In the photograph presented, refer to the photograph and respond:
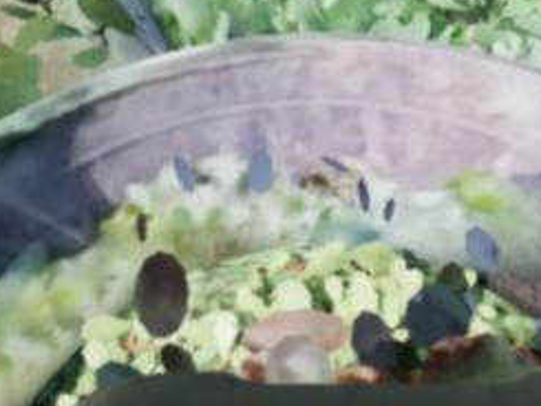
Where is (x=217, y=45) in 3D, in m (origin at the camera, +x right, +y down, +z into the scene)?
(-0.022, -0.066, 0.263)

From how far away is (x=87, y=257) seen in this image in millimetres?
299

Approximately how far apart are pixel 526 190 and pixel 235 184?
0.138 metres

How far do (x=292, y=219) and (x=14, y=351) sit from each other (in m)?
0.148

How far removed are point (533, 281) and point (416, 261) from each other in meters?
0.061

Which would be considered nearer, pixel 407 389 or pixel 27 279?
pixel 407 389

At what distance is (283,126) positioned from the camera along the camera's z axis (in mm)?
292

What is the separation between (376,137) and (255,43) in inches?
2.88

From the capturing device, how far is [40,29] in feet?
2.458

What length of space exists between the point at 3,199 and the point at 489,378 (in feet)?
0.641

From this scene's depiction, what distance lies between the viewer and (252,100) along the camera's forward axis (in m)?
0.279

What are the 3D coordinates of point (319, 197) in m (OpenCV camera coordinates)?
(0.026, -0.003, 0.326)

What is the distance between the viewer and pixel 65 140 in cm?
25.7

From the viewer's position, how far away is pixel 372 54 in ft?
0.851

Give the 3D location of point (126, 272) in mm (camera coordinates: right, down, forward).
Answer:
(-72, 35, 323)

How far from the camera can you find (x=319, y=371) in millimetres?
110

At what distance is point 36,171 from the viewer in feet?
0.840

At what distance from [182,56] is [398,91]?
93mm

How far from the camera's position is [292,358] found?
0.108 m
